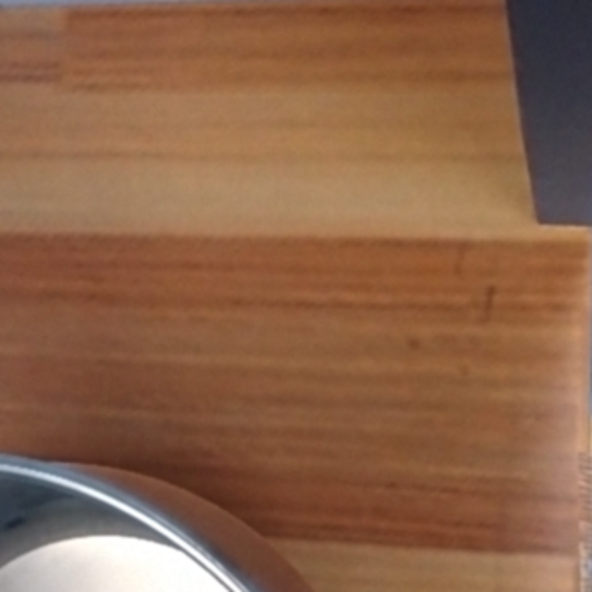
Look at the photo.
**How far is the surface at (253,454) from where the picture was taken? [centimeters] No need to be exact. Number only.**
21

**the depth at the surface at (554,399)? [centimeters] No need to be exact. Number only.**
19

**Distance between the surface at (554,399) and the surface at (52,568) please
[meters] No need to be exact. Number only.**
0.09

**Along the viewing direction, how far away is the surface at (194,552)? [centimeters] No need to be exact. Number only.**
13

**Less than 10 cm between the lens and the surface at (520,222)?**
nope

